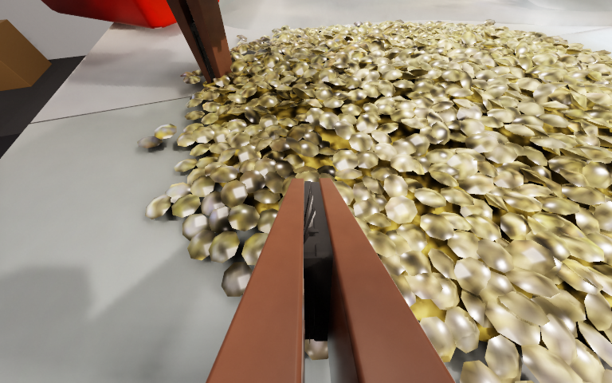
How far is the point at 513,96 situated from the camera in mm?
111

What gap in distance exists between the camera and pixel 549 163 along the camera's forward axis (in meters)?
0.091

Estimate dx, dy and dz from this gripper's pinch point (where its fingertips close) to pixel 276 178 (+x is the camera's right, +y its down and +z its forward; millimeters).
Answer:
(-16, -14, 21)

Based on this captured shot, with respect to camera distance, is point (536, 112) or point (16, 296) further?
point (536, 112)

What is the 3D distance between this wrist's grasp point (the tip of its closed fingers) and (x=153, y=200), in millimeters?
77

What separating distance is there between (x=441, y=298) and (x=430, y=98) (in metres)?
0.113

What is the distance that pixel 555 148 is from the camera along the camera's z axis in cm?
8.8

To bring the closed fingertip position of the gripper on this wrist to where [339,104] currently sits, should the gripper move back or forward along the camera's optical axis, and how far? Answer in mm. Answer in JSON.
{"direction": "forward", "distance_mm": 42}

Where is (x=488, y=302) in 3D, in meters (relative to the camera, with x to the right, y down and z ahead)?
(0.064, 0.039, 0.064)

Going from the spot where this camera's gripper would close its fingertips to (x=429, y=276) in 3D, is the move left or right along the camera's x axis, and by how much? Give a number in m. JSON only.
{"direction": "right", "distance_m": 0.045}

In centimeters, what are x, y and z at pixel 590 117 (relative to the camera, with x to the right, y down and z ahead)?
(15.0, -3.9, 9.6)

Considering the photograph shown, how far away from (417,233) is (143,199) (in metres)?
0.135

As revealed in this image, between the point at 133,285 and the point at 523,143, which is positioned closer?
the point at 133,285

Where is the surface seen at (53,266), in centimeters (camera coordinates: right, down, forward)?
(-10.6, 3.2, 7.7)

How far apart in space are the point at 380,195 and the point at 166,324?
103 mm

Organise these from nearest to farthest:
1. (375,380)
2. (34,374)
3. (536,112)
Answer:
(375,380) → (34,374) → (536,112)

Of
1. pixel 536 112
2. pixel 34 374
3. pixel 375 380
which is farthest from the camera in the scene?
pixel 536 112

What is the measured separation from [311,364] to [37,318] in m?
0.101

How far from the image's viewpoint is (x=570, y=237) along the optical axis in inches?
2.89

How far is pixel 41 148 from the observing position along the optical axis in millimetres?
118

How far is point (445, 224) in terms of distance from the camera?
75mm

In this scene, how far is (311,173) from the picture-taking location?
3.43 inches

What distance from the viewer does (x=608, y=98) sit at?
0.325 feet

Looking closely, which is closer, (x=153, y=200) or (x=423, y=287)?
(x=423, y=287)

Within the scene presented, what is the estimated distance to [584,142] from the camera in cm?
9.2

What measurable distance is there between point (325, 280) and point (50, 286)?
4.52 inches

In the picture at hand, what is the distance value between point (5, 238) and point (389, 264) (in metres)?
0.172
